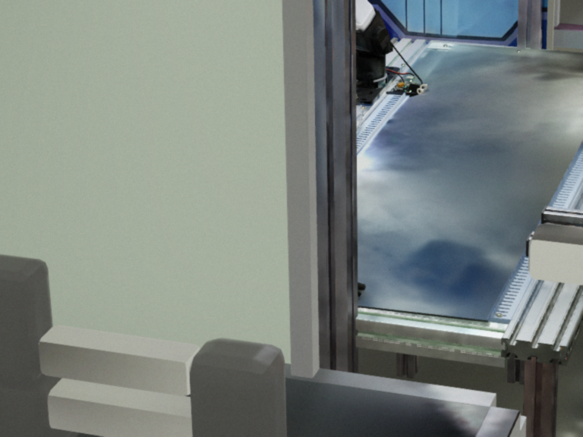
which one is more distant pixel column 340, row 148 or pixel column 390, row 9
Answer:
Pixel column 390, row 9.
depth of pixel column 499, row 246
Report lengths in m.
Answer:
2.67 m.
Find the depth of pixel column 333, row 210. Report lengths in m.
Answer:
2.40 m.
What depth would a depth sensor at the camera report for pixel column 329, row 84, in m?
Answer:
2.33 m.
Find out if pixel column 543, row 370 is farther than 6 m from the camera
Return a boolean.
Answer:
False
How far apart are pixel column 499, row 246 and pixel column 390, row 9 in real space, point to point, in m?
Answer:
1.06 m.
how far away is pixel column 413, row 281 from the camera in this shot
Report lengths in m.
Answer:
2.57 m.
